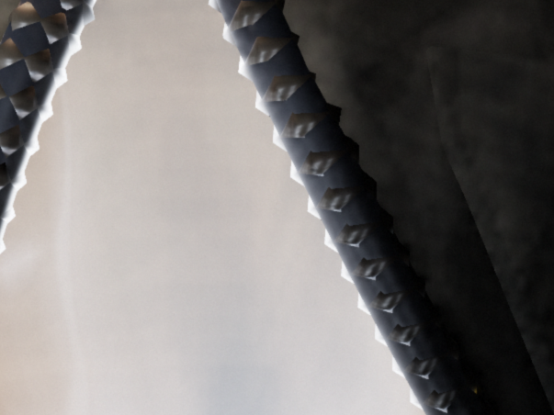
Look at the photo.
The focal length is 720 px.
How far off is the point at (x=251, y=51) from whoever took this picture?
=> 28 millimetres
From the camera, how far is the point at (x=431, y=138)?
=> 27 millimetres
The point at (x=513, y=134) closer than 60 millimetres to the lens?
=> Yes
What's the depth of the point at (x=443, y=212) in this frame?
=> 27 millimetres
